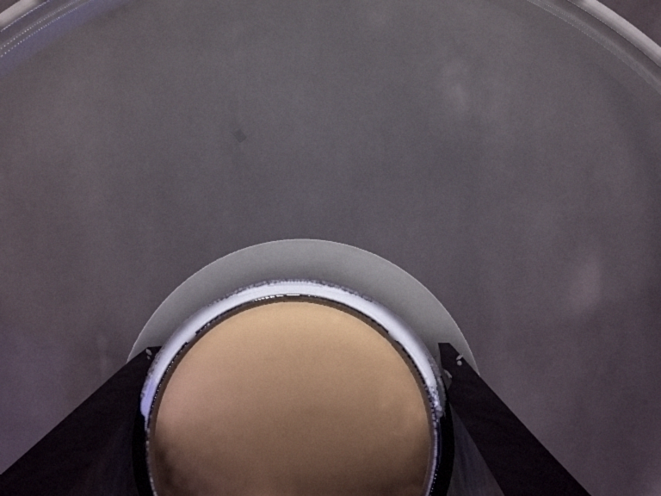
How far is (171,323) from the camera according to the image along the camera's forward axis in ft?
0.395

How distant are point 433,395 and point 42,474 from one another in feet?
0.170

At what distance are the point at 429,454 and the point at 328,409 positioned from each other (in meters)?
0.016

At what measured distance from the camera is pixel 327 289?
0.319 feet

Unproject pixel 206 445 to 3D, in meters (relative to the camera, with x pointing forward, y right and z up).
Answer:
(0.091, -0.017, -0.027)

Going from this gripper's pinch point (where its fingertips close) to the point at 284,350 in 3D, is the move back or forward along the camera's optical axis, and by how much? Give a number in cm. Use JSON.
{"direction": "back", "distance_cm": 2.2}

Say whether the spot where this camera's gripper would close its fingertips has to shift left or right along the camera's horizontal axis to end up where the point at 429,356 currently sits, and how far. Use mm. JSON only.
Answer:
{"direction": "right", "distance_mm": 20}

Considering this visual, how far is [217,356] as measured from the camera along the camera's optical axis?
0.094 meters

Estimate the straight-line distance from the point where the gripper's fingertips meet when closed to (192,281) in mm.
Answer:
26

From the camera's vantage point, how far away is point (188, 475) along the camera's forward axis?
9.1cm

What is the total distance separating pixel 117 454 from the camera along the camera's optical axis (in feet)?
0.298

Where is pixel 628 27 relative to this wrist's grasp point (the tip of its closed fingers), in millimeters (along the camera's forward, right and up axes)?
(40, 75, 73)

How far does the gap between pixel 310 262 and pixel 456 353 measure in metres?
0.031

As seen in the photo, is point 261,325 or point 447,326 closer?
point 261,325

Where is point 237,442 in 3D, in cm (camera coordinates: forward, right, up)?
(9.1, -1.3, -2.6)

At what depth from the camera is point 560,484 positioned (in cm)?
8.0

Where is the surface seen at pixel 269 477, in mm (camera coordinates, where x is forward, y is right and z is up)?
(90, -8, -31)

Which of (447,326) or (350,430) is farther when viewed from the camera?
(447,326)

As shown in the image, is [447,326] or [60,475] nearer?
[60,475]

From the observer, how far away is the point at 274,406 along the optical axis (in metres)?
0.091

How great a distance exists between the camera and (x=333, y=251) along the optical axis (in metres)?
0.123

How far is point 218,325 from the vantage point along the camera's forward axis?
0.315ft

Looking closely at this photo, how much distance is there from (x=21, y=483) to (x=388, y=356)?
4.9 centimetres
